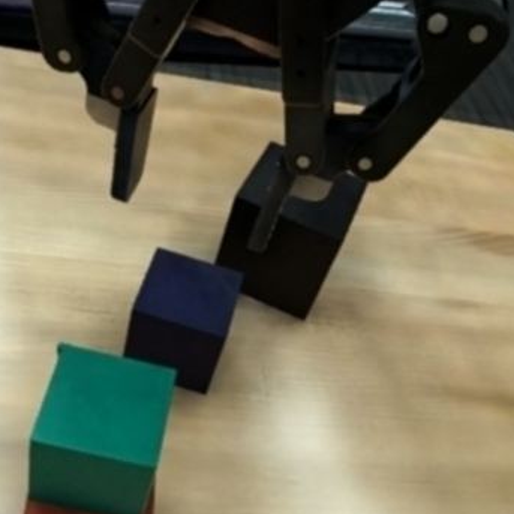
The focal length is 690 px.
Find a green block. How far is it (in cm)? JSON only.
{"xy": [116, 471], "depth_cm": 24.1}
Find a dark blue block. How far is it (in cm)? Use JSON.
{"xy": [198, 301], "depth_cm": 35.4}
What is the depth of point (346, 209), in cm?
40.0
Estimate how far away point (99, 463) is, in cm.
23.9
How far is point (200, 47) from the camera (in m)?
0.668
